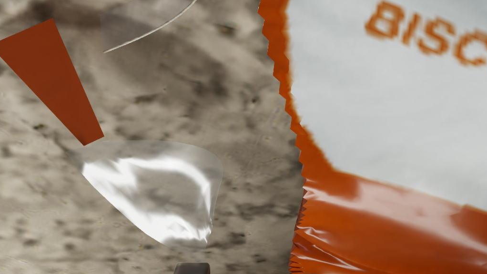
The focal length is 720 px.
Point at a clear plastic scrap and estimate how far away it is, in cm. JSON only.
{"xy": [140, 170], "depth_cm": 18.2}
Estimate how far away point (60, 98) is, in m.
0.175
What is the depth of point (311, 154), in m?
0.163
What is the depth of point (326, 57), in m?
0.153
